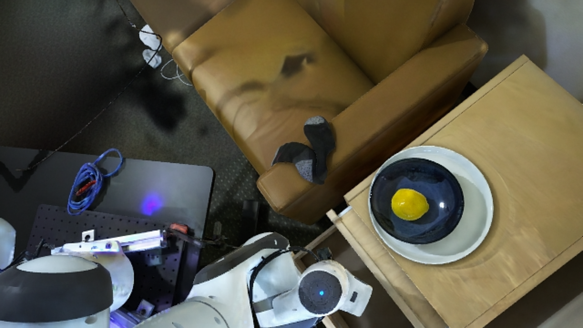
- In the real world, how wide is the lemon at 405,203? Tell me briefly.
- Around 7.7 cm, I'd say.
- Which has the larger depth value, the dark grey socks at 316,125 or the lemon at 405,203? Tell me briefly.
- The dark grey socks is the more distant one.
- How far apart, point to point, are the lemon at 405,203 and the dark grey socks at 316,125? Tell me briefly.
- Looks like 30.9 cm.
